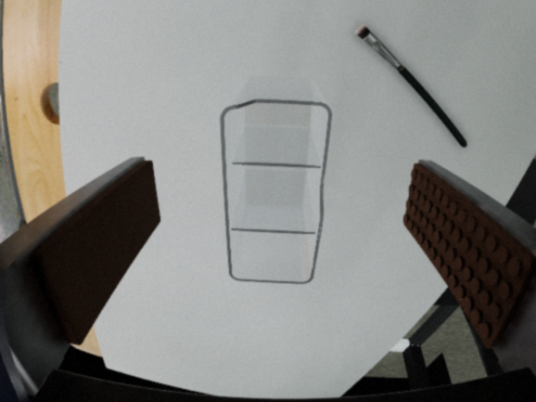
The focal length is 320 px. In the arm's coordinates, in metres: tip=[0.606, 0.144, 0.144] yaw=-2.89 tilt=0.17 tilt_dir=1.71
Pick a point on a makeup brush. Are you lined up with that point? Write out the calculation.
Makeup brush: at (368, 35)
Going straight down, the gripper lands at: (280, 81)
Gap right in the image ≈ 0.068 m
Gap up in the image ≈ 0.043 m
Image right, in the arm's axes = (cos(yaw), sin(yaw)) = (cos(-2.89), sin(-2.89)) = (-0.969, -0.249)
Image up, in the arm's axes = (-sin(yaw), cos(yaw)) = (0.249, -0.969)
Move = gap right × image right + gap up × image up = 0.068 × (-0.969, -0.249) + 0.043 × (0.249, -0.969) = (-0.055, -0.059) m
Target = tip + move = (0.606, 0.144) + (-0.055, -0.059) = (0.551, 0.085) m
Distance to move = √((-0.055)² + (-0.059)²) = 0.081 m
Lined up (within 0.02 m)? 0.081 ≥ 0.02, so no
